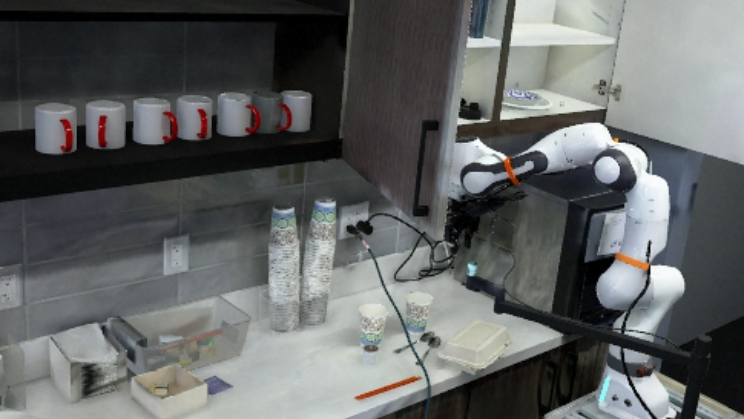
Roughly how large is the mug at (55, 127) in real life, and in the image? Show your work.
True span ≈ 11.8 cm
Edges: (55, 103), (55, 155)
Apparent span = 155 - 103 = 52 px
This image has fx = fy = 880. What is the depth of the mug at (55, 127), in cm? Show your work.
Distance from the camera = focal length × true span / apparent span = 880 × 11.8 / 52 = 199.7 cm
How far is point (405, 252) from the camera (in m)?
3.118
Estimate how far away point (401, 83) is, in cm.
200.9
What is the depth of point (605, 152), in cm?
224.5
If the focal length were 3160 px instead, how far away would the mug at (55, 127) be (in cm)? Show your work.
Distance from the camera = focal length × true span / apparent span = 3160 × 11.8 / 52 = 717.1 cm
